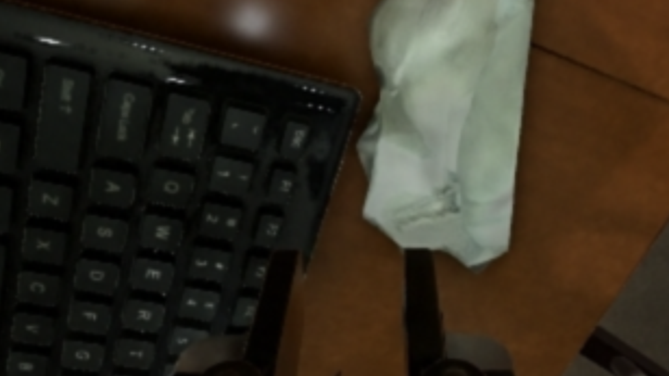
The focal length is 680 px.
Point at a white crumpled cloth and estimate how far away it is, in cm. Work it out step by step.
Location: (433, 74)
Edge pixels: (373, 65), (525, 81)
Apparent size = sqrt((525 - 373)^2 + (81 - 65)^2) = 153 px
Actual size: about 6.1 cm
Depth = focal length * actual size / apparent size = 680 * 6.1 / 153 = 27.1 cm
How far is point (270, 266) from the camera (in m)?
0.15
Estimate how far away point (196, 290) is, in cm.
25.7
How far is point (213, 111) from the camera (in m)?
0.23
